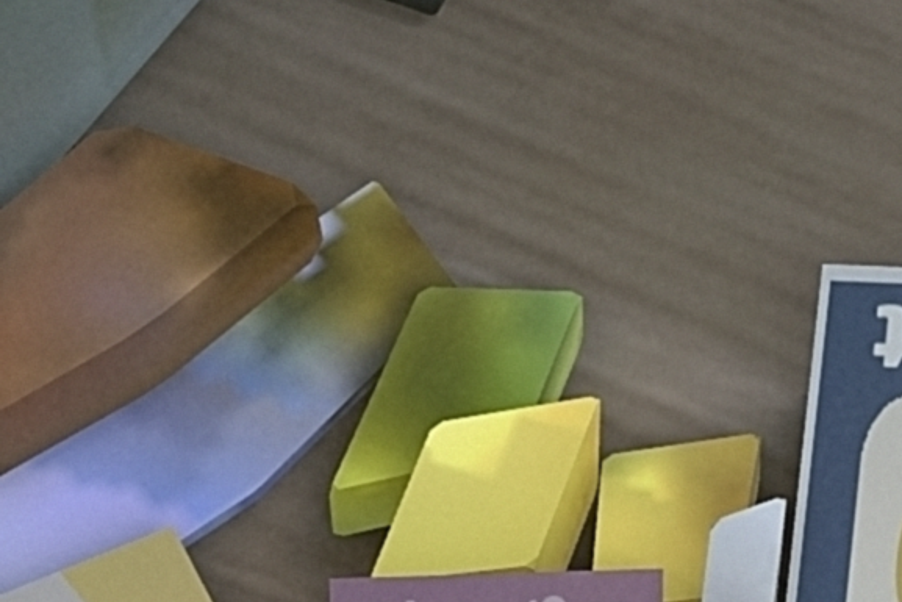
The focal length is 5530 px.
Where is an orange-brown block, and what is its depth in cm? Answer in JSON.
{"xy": [85, 236], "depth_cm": 111.9}
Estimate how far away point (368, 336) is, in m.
1.132
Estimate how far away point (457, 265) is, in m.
1.146
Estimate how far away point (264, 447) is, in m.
1.119
